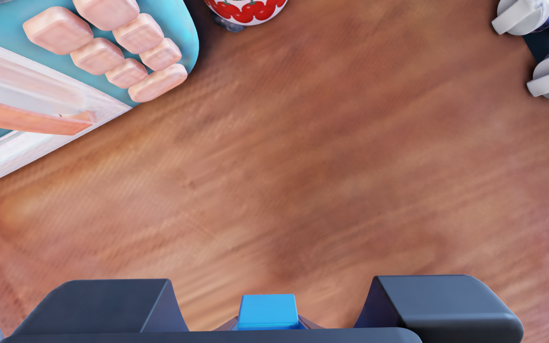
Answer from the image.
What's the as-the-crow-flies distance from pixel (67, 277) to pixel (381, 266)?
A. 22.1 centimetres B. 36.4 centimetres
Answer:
A
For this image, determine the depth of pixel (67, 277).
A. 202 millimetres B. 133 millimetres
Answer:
A
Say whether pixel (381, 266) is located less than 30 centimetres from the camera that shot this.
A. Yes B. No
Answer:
A
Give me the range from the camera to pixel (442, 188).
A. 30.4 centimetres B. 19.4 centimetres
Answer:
B
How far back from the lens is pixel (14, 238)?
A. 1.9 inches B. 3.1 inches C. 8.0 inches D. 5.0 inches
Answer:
C
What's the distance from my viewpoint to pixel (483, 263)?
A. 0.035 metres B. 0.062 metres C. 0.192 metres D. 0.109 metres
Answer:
C
